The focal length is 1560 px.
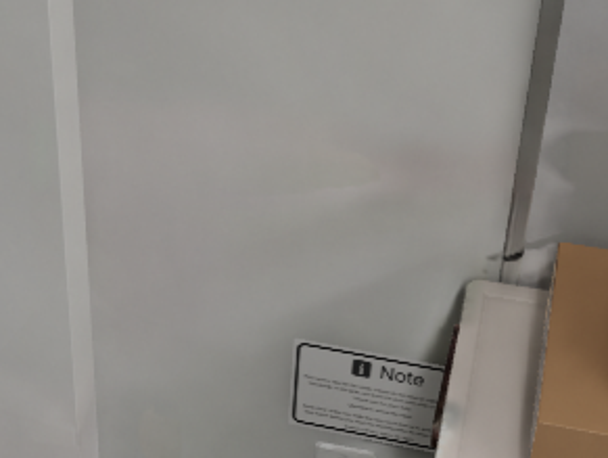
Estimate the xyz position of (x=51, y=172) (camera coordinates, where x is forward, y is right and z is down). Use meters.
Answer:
(1.331, -0.217, -0.048)

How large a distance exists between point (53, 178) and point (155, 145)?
13.15 inches

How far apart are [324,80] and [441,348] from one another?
0.367 m

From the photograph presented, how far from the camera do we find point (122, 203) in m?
1.723

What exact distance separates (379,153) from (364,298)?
200mm

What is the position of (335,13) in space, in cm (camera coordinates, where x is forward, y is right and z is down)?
(151.4, 3.0, -20.9)

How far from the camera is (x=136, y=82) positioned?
5.294 ft

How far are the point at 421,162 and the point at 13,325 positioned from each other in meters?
0.446

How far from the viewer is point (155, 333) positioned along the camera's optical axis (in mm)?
1839

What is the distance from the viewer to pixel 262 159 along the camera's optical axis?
1645 millimetres

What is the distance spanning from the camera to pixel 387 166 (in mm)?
1617

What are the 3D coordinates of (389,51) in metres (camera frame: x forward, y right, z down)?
(1.529, 0.084, -0.174)

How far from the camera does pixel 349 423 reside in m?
1.866

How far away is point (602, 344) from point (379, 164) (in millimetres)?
309

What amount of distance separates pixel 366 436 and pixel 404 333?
0.177 metres

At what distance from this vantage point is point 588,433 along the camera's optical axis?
136.9 centimetres

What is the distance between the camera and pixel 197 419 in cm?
191.7

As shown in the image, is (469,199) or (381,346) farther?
(381,346)

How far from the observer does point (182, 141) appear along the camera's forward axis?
1650 millimetres
